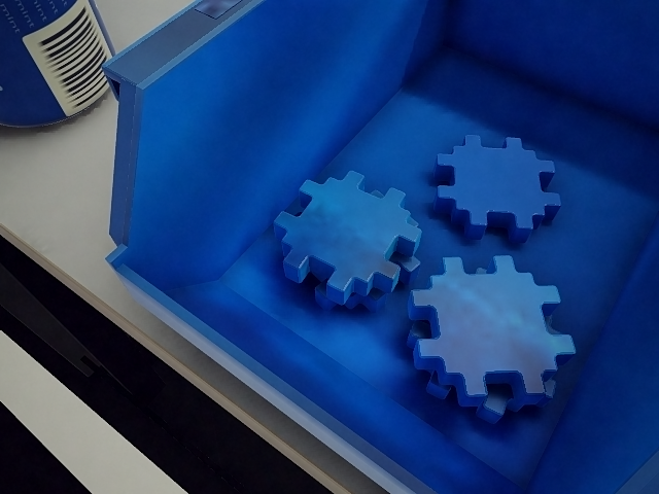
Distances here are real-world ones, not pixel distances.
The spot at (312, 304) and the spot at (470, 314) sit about 4.5 centimeters from each other.
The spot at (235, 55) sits 11.2 centimeters from the camera.
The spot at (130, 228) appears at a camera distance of 11.2 centimeters.
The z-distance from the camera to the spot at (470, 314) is 12.9 centimeters.
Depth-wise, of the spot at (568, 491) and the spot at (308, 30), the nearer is the spot at (568, 491).
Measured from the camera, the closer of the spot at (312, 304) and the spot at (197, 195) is the spot at (197, 195).
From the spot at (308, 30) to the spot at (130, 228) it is 6.6 centimeters.
